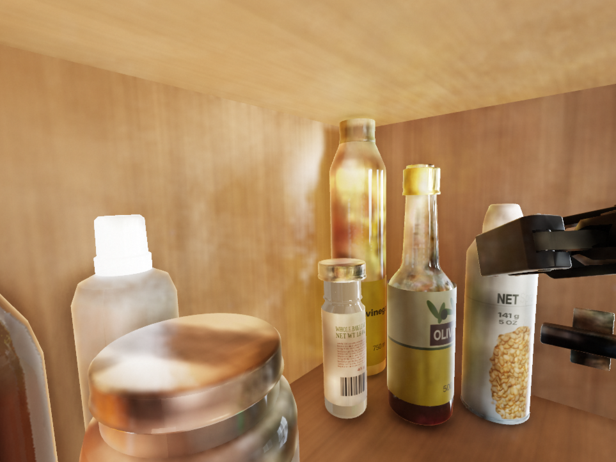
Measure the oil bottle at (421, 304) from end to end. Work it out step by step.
True size ≈ 19.7 cm
Edge pixels: (421, 195), (421, 424)
Apparent size = 424 - 195 = 229 px
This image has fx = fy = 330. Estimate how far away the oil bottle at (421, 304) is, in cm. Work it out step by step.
Depth = focal length × true size / apparent size = 330 × 19.7 / 229 = 28.4 cm
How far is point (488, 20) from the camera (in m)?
0.162
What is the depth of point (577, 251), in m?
0.186
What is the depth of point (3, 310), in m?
0.148
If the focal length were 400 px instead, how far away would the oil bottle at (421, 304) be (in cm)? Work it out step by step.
Depth = focal length × true size / apparent size = 400 × 19.7 / 229 = 34.4 cm
